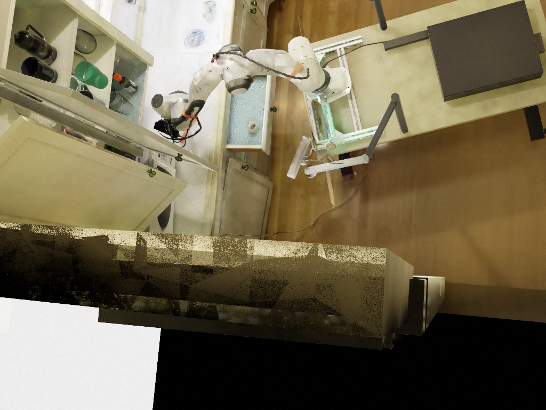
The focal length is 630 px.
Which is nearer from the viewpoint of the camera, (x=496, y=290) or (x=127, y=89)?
(x=127, y=89)

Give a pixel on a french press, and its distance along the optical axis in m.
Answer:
[49,57], 2.394 m

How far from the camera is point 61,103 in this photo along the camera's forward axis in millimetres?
2139

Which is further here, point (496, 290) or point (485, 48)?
point (496, 290)

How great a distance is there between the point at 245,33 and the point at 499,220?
180.9 centimetres

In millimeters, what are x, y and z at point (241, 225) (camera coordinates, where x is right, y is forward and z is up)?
(-177, 3588, -114)

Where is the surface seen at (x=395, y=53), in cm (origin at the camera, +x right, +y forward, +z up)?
(60.9, 312.7, 74.9)

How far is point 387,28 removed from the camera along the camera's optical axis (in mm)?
3154

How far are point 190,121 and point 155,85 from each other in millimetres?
592

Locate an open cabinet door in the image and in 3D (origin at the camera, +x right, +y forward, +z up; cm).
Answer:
(72, 102), at (-63.0, 197.8, 32.0)

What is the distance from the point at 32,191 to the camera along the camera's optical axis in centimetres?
206.8

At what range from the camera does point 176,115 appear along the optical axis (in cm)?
290.5

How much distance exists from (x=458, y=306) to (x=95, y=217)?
7.170ft

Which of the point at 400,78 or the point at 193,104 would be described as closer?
the point at 193,104

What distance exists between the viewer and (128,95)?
2993mm

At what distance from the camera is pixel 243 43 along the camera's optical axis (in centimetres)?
355.3

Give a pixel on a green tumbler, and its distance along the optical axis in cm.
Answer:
(82, 73), 262.5 cm

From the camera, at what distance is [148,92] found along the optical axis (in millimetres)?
3379

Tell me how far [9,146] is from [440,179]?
2.64 metres

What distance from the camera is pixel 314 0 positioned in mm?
4152
